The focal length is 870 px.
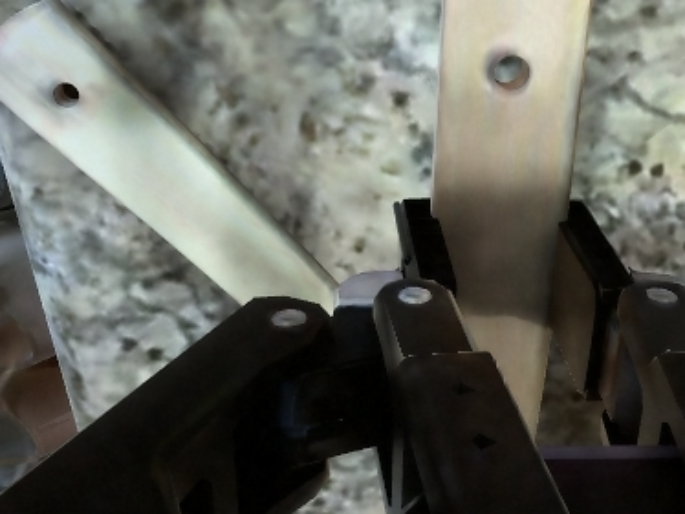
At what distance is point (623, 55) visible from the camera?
0.724 ft

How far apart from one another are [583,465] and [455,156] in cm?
6.8

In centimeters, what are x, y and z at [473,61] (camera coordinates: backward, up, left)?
(-14.4, 3.3, -2.2)

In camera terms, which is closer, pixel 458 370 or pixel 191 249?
pixel 458 370

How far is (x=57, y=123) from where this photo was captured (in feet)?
0.706

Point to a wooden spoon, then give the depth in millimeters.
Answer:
(484, 207), 155 millimeters

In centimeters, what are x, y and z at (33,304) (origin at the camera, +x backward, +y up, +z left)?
(-56.1, -2.9, 19.3)

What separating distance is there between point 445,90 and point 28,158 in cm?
13.2

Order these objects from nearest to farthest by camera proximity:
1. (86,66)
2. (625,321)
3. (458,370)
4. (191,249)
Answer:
1. (458,370)
2. (625,321)
3. (86,66)
4. (191,249)

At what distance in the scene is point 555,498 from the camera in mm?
82

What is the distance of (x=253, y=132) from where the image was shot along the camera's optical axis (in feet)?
0.752

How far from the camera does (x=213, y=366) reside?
0.110m

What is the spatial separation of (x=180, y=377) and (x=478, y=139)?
0.070 metres

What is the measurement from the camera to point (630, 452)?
0.327 feet

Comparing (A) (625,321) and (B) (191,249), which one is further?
(B) (191,249)

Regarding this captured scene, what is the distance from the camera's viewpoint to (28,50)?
0.679 ft

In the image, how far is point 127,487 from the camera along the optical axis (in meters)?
0.090

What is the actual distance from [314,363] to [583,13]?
2.91 inches
